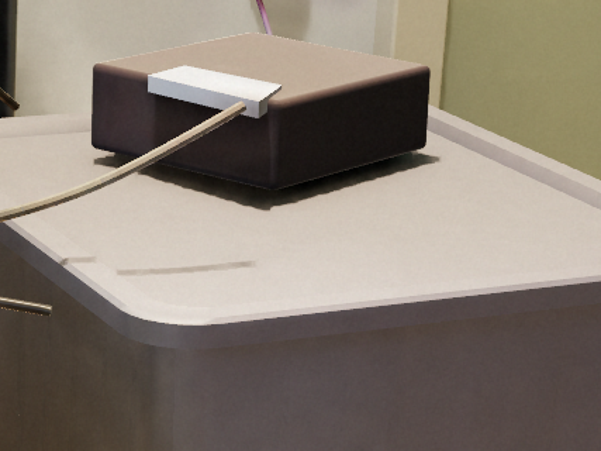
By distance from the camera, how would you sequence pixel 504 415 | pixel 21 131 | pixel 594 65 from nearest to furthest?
1. pixel 504 415
2. pixel 21 131
3. pixel 594 65

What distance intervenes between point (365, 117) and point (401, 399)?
0.206 m

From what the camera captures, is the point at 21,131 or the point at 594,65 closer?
the point at 21,131

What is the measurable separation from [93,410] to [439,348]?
0.151 m

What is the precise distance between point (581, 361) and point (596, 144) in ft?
4.301

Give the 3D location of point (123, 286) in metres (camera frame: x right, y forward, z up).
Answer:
(-0.072, 0.993, -0.025)

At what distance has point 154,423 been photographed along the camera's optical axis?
39.03 inches

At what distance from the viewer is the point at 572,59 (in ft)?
7.589

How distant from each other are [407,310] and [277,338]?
59 millimetres

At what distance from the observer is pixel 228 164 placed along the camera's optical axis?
1.155 metres

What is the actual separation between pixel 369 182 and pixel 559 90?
1144 millimetres

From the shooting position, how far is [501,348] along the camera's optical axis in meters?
1.042

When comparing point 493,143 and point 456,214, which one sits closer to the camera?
point 456,214

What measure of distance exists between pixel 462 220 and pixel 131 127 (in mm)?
172

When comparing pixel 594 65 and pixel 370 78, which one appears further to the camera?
pixel 594 65

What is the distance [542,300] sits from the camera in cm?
102.7

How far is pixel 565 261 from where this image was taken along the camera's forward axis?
1.079 m

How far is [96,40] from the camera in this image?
2045mm

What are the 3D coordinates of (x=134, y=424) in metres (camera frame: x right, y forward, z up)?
(-0.069, 1.007, -0.082)

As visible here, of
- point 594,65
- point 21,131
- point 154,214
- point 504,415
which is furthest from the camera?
point 594,65

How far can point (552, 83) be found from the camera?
7.571ft

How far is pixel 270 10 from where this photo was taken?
6.995 ft

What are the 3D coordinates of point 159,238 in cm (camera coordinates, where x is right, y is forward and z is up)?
(-6.3, 108.4, -0.6)
